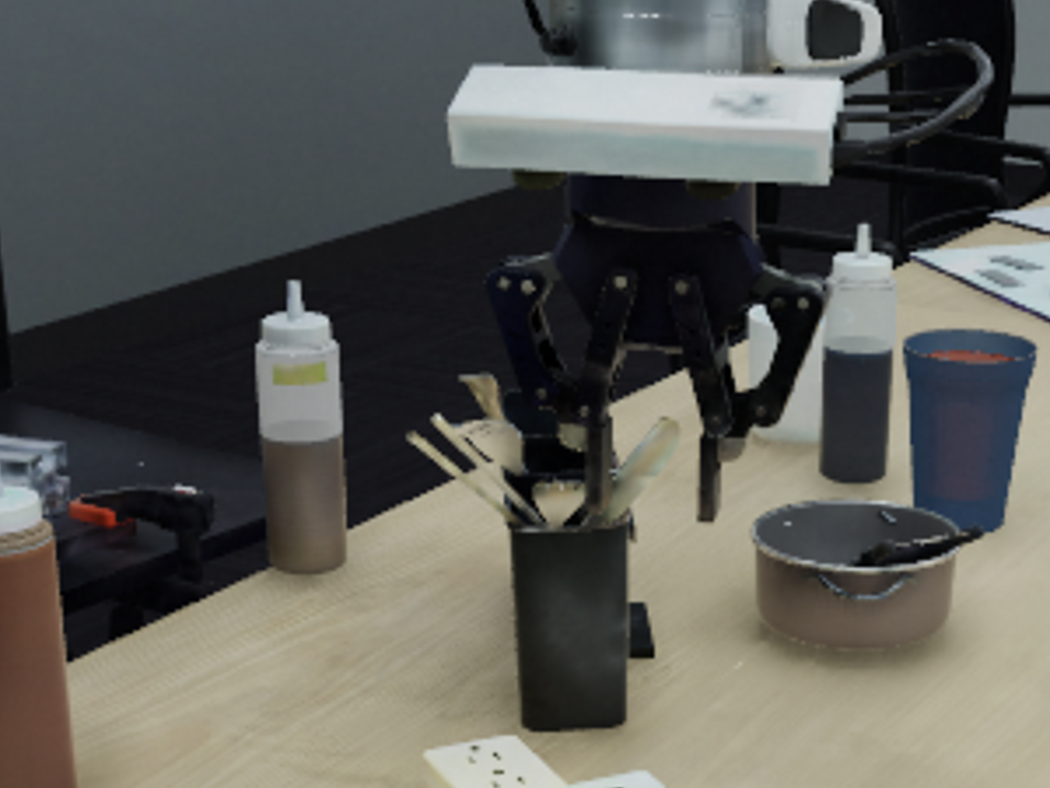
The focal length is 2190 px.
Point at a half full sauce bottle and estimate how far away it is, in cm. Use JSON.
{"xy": [295, 548], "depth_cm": 132.0}
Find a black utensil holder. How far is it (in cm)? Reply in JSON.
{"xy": [551, 614], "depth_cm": 109.7}
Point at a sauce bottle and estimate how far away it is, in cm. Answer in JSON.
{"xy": [8, 621], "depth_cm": 97.4}
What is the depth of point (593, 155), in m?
0.768
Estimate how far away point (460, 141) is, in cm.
77.3
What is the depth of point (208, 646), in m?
1.224
